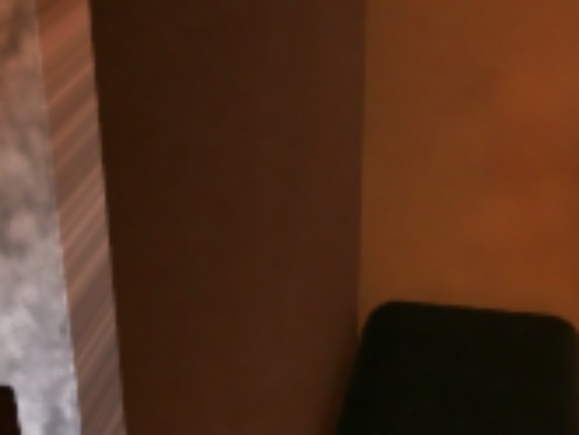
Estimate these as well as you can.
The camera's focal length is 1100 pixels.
Question: Tell me the distance between the camera and the point at 391,306. Measure in mm.
Answer: 1227 millimetres

Question: Let me know the depth of the point at 450,324. Measure in mm.
Answer: 1193 millimetres

Question: How far is the point at 503,317 from me, looking through this camera in mm?
Answer: 1201 millimetres

Question: Tell me the distance from the viewpoint to the point at 415,398. Measure in mm.
Answer: 1086 millimetres

Question: Depth to the point at 391,317, please. Measure in mm.
Answer: 1209 millimetres

